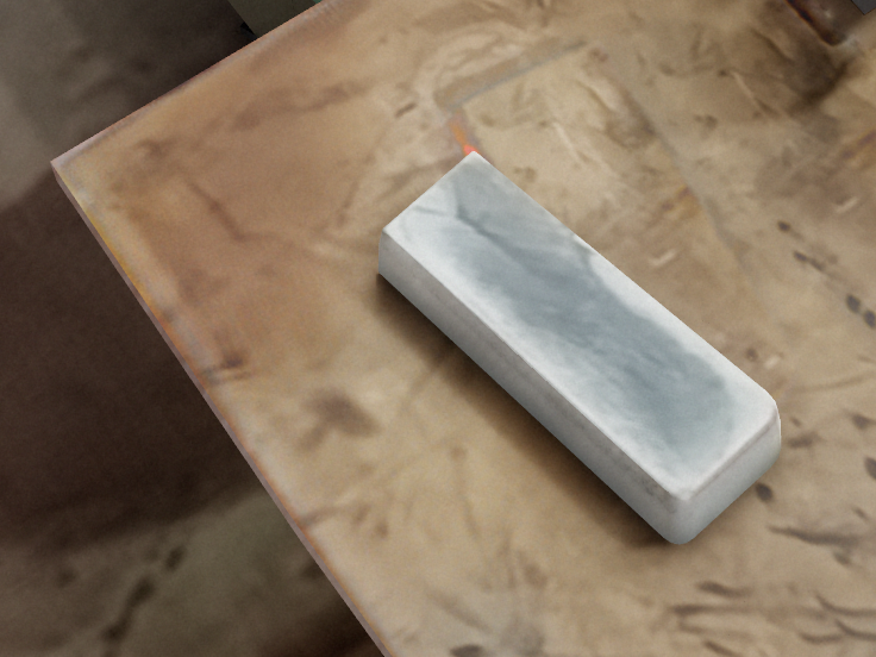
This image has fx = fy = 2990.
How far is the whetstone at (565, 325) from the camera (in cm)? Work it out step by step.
Physical size ≈ 18.6 cm
Edges: (423, 193), (743, 491)
Apparent size = √((743 − 423)² + (491 − 193)²) = 437 px
Depth = focal length × physical size ÷ apparent size = 2990 × 18.6 ÷ 437 = 127.3 cm
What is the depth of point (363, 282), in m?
1.287
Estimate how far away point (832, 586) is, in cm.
121.2
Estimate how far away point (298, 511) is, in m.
1.236
